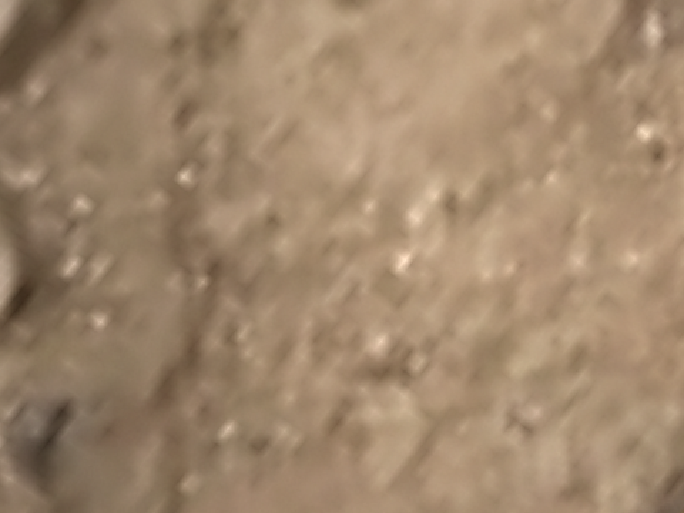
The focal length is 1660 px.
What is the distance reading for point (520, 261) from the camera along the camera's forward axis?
0.771 feet

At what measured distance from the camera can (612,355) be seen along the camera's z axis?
0.24m

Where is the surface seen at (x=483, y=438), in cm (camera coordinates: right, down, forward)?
(2.0, 2.6, 23.6)

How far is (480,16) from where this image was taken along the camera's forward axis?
231 millimetres

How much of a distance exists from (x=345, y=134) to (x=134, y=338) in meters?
0.04

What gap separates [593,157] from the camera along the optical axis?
0.773 ft

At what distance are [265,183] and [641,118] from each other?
2.17 inches

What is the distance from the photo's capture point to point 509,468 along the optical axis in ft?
0.78

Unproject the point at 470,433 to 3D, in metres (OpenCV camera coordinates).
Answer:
(0.018, 0.025, 0.236)

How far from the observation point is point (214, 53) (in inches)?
8.84

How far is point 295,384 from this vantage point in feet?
0.76

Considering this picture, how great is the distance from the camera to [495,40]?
232 millimetres

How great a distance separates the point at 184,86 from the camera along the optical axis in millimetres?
224

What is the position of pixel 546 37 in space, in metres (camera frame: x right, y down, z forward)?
(0.029, -0.031, 0.233)

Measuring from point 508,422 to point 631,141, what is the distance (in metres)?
0.04

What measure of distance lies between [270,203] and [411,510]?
0.05 meters

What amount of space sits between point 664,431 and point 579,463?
0.01 m

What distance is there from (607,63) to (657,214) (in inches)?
0.91
